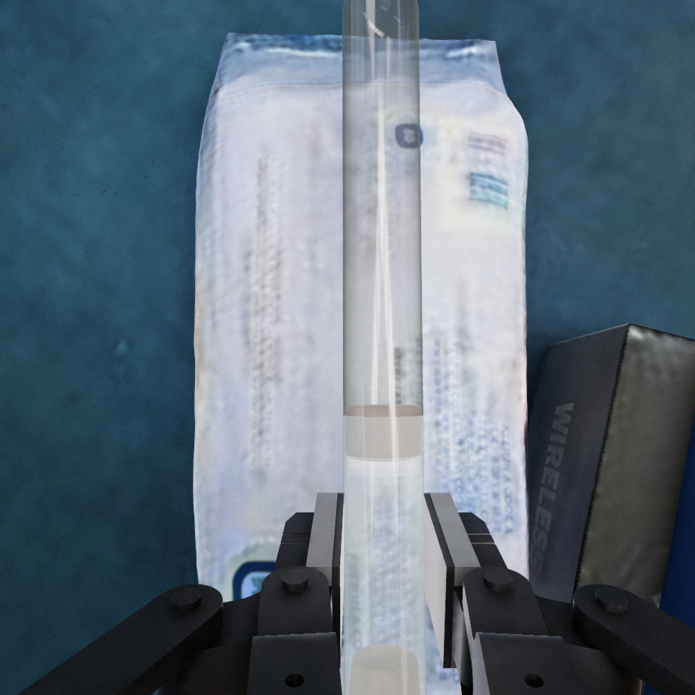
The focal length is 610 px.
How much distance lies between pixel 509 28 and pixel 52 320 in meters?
0.232

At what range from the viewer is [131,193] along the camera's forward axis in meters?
0.261

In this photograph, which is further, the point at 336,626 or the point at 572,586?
the point at 572,586

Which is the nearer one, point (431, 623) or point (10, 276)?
point (431, 623)

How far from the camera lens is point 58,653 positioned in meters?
0.249

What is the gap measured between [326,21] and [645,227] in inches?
6.43

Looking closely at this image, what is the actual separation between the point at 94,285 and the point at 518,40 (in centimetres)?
21.0

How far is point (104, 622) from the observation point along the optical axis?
250mm

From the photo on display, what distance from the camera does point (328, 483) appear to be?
195mm

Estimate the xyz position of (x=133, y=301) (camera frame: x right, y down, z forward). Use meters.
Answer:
(-0.090, -0.019, 0.258)

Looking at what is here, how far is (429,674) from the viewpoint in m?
0.196

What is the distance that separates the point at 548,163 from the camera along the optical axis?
261 mm

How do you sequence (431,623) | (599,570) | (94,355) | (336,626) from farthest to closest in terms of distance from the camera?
(94,355), (431,623), (599,570), (336,626)

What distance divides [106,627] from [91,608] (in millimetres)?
10

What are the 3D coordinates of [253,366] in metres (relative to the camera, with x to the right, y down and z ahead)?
(-0.031, 0.006, 0.198)

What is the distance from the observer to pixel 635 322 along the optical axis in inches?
10.10

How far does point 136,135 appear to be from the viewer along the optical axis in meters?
0.263
